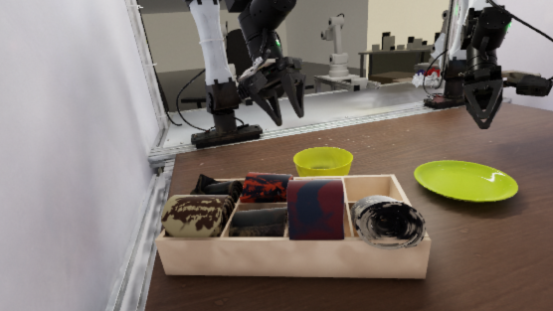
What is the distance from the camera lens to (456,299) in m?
0.279

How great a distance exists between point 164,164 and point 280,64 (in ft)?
1.513

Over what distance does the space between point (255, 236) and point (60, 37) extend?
1.284 ft

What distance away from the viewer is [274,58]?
0.505 meters

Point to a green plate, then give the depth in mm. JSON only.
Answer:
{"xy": [451, 183], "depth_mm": 486}

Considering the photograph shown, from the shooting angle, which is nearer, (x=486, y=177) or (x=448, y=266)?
(x=448, y=266)

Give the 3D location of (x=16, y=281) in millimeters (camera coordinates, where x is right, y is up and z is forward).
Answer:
(-218, -107, 244)

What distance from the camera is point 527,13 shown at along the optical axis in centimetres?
92.6

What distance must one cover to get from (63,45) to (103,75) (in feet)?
0.485

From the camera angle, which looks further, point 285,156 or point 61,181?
point 285,156

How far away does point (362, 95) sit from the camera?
4.150 feet

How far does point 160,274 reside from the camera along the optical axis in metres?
0.356

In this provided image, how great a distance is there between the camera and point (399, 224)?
30.1 centimetres

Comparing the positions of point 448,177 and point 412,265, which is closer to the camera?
point 412,265

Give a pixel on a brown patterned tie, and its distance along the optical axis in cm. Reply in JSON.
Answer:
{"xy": [178, 209], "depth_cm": 34.1}

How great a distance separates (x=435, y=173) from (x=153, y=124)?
826 millimetres

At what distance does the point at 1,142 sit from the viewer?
0.864 ft

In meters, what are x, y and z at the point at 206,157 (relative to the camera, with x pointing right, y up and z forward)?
(-0.176, -0.007, 0.731)

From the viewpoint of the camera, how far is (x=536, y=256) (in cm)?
31.9
